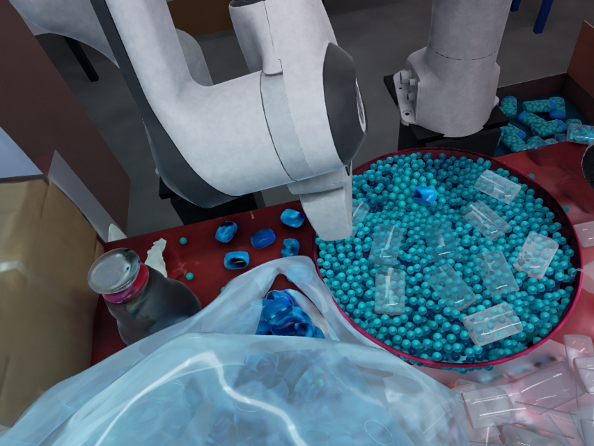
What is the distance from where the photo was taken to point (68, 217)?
0.578 m

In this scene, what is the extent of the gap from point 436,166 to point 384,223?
14.9cm

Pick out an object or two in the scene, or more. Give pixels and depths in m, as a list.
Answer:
- clear tube (490,405): 0.394 m

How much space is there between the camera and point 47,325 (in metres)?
0.476

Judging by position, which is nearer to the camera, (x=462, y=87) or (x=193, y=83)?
(x=193, y=83)

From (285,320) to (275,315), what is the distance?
0.071 ft

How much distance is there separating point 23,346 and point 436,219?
50.5cm

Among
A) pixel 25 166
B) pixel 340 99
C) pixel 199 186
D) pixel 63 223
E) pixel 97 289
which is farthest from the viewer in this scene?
pixel 25 166

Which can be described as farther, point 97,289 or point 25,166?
point 25,166

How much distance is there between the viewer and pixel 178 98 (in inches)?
12.48

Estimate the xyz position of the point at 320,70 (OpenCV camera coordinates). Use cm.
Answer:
(1.8, -11.4, 30.3)

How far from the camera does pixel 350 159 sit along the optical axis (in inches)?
13.17

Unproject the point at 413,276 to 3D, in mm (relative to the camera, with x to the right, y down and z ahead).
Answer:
(157, 71, 538)

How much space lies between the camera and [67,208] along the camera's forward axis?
58.2 cm

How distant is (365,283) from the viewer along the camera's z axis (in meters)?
0.543

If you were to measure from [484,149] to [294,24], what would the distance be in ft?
1.809

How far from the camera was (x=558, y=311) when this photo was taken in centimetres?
47.5

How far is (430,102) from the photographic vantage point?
2.257 ft
